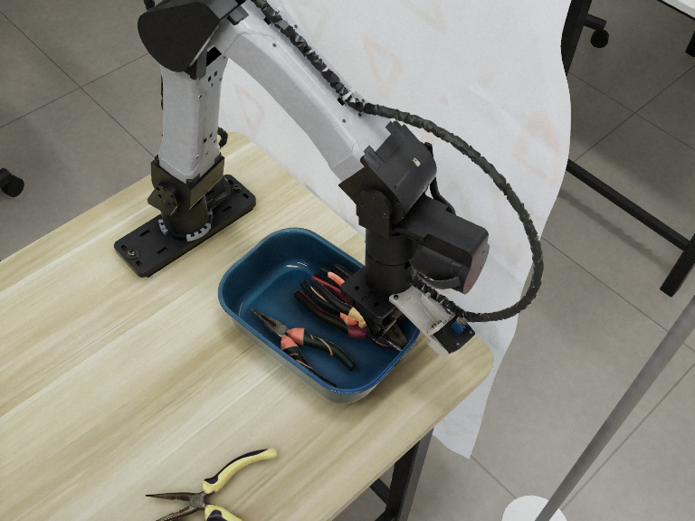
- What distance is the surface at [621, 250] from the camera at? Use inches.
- Approx. 79.8 inches
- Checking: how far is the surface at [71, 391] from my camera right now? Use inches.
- Approx. 36.4 inches
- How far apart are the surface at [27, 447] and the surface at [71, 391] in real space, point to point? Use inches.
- Approx. 3.2 inches
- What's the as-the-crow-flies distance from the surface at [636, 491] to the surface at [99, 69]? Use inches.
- Approx. 75.7 inches
